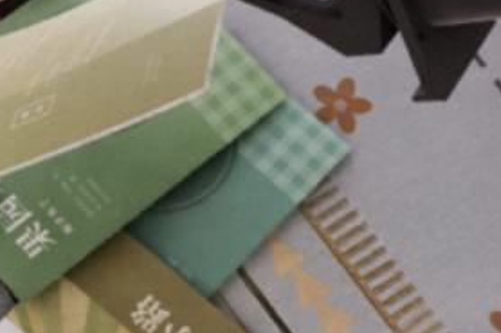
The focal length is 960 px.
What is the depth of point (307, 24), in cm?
39.9
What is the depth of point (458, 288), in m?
0.65
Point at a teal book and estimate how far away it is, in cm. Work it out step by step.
Pixel: (218, 202)
Edges: (164, 264), (309, 112)
Span in pixels = √((309 − 164)² + (264 − 112)²) = 210 px
Real span ≈ 14.6 cm
Distance = focal length × real span / span in pixels = 960 × 14.6 / 210 = 66.7 cm
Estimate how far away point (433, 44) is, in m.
0.38
